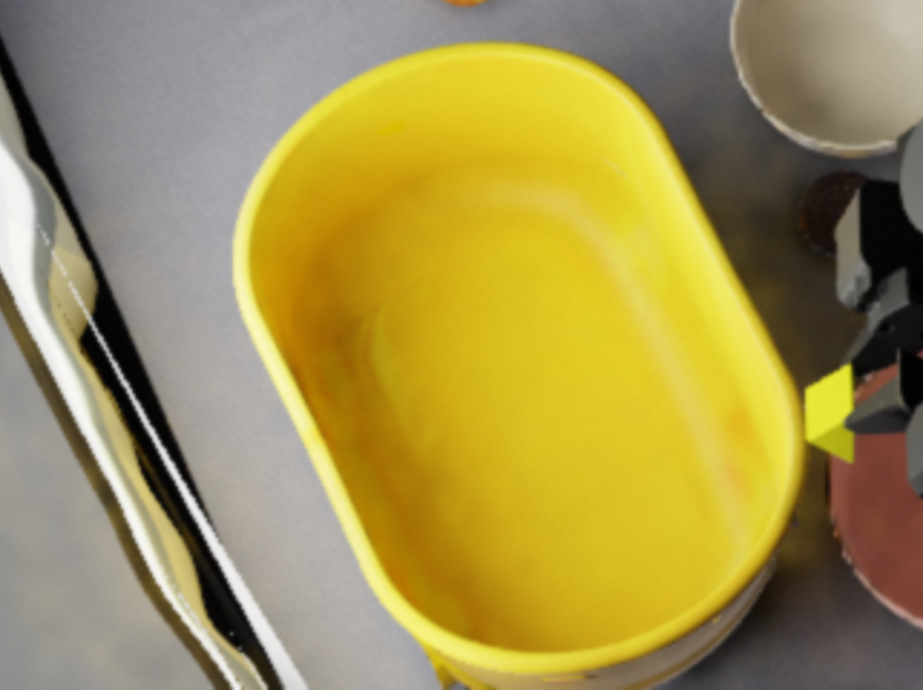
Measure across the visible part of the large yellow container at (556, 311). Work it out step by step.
True size: about 31.0 cm
Edges: (376, 69), (678, 673)
Size in pixels = sqrt((678 - 376)^2 + (673 - 69)^2) = 675 px
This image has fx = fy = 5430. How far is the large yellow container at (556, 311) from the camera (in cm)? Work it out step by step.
Distance = focal length * true size / size in pixels = 5430 * 31.0 / 675 = 249.4 cm
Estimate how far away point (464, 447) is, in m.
2.57
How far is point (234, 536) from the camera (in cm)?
256.4
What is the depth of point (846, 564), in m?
2.55
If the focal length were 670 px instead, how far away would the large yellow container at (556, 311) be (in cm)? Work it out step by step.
Distance = focal length * true size / size in pixels = 670 * 31.0 / 675 = 30.8 cm
